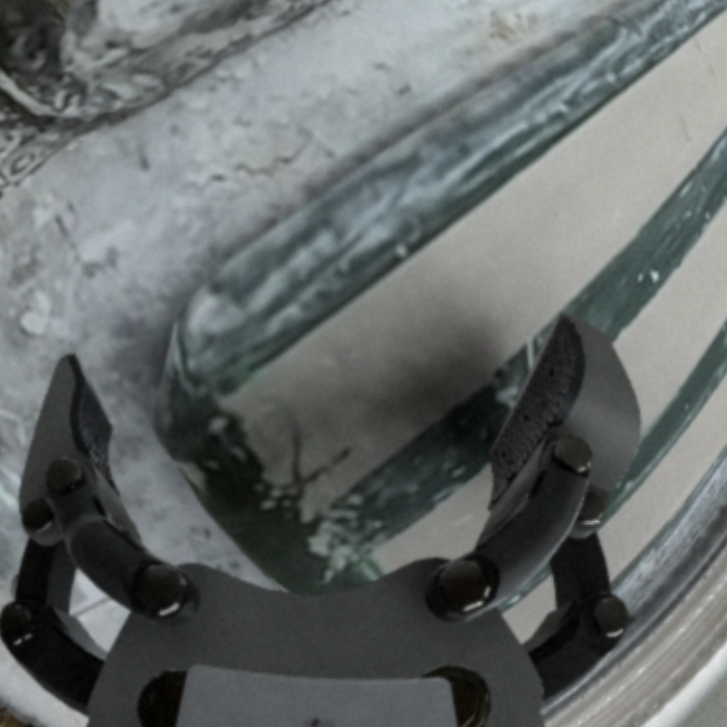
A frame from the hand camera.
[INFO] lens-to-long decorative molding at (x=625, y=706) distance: 22 cm.
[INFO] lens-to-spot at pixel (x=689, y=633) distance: 23 cm.
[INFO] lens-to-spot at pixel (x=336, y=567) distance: 14 cm.
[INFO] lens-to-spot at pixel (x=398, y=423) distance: 13 cm.
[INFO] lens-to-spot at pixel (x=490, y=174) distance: 13 cm.
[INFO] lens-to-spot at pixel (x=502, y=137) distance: 13 cm.
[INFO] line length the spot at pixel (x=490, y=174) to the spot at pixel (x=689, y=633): 34 cm.
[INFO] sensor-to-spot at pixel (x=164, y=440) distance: 12 cm.
